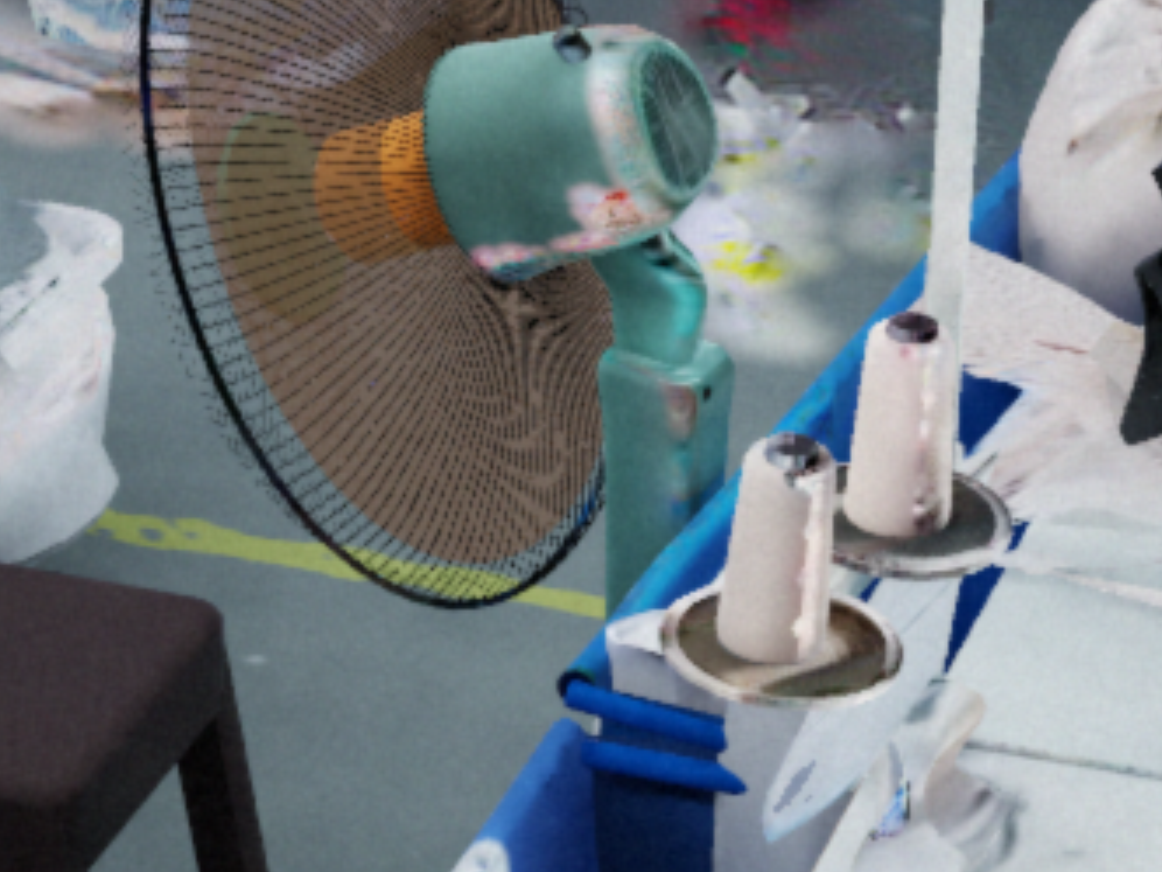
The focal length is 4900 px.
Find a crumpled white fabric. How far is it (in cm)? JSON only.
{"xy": [943, 803], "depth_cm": 254.3}
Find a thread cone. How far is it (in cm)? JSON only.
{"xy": [782, 502], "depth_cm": 221.7}
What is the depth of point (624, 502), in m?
2.903
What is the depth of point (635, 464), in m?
2.887
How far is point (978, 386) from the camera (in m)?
3.325
